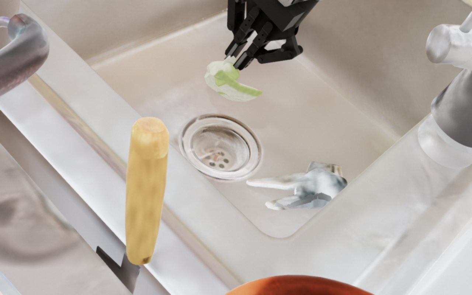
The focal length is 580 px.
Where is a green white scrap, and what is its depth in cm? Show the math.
Position in the image: (219, 76)
Endpoints: (213, 61), (245, 101)
Size in pixels = √((245 − 213)² + (101 − 61)²) = 51 px
True size ≈ 7.2 cm
Depth = focal length × true size ÷ size in pixels = 580 × 7.2 ÷ 51 = 81.9 cm
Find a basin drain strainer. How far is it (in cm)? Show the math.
Position in the image: (229, 146)
Endpoints: (189, 145), (249, 154)
Size in pixels = √((249 − 189)² + (154 − 145)²) = 61 px
True size ≈ 8.6 cm
Depth = focal length × true size ÷ size in pixels = 580 × 8.6 ÷ 61 = 81.8 cm
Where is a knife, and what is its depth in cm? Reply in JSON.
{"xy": [147, 137], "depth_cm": 29.8}
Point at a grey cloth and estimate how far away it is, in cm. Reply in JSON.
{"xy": [311, 188], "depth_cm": 74.2}
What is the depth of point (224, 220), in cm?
41.1
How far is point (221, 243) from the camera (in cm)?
39.8
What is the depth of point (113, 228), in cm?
37.3
